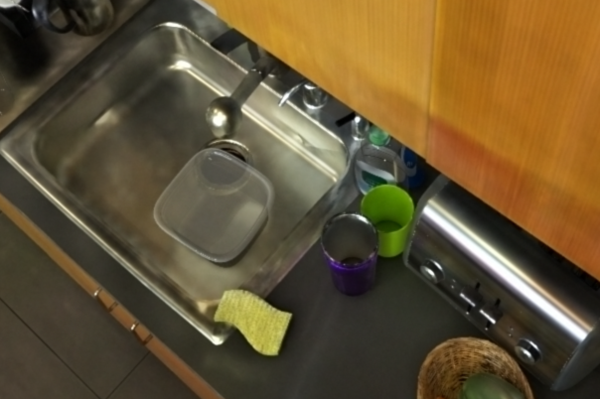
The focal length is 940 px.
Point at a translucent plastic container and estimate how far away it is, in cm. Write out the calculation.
Position in the image: (219, 231)
Edge pixels: (186, 246), (243, 161)
Apparent size = sqrt((243 - 186)**2 + (246 - 161)**2) = 102 px
True size ~ 17.8 cm
Depth = focal length * true size / apparent size = 940 * 17.8 / 102 = 164.0 cm
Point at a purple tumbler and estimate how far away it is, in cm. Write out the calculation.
Position in the image: (352, 266)
Edge pixels: (324, 254), (377, 254)
Apparent size = 377 - 324 = 53 px
True size ~ 7.6 cm
Depth = focal length * true size / apparent size = 940 * 7.6 / 53 = 134.8 cm
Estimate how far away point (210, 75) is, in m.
1.850
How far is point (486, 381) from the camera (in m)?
1.297
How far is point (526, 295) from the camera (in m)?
1.245
